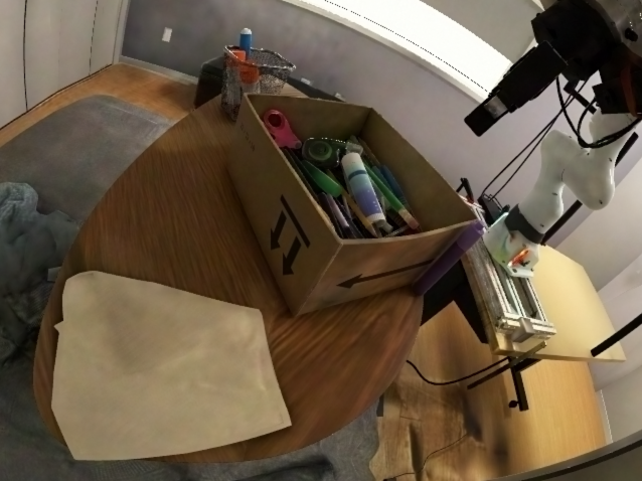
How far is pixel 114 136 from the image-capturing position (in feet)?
3.15

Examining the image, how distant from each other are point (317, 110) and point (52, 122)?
119.1 centimetres

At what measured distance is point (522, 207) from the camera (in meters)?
0.70

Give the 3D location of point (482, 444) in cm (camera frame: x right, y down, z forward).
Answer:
(84.6, 106.8, 122.7)

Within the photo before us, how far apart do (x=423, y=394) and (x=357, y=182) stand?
1.35m

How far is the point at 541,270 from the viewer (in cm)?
101.0

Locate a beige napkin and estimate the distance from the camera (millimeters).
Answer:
(188, 347), 219 millimeters

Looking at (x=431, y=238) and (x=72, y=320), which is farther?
(x=431, y=238)

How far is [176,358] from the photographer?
209 mm

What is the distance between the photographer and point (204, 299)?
252mm

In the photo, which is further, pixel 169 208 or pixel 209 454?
pixel 169 208

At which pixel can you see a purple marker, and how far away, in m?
(422, 286), 0.338 m

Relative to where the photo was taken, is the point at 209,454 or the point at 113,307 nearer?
the point at 209,454

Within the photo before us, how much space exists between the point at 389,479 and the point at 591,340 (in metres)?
0.97

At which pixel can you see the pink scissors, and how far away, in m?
(288, 140), 0.376 m

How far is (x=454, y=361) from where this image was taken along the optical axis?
5.044ft

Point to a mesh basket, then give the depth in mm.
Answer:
(223, 107), 477 mm

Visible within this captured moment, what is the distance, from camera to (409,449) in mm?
1100

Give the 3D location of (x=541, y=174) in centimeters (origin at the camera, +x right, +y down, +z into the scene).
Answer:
(57.0, -17.0, 64.8)

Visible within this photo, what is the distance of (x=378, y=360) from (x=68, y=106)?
154.2cm

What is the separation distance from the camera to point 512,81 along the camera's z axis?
188 mm
